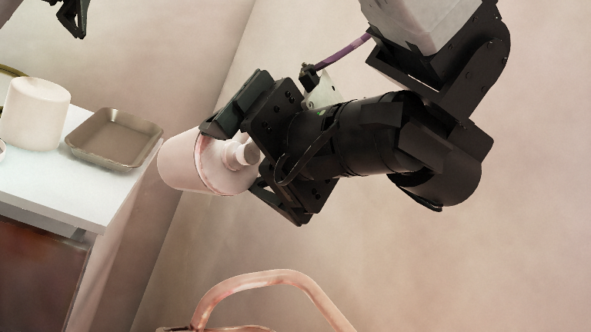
Prompt: Give me the range from the camera to point (158, 179).
Response: 49.3in

Prompt: Quick one: the metal tray at (125, 136) or the white jar at (46, 112), which is farther out from the camera?
Response: The metal tray

Prompt: Where along the depth axis is point (436, 267), counting from the camera?
Response: 24.0in

Prompt: Let me know the depth of point (52, 202).
Response: 25.5in

Prompt: Distance of the pink trolley cart at (266, 278) from the lens?
Response: 26.7in

Prompt: depth from camera for point (107, 290)
Response: 52.9in

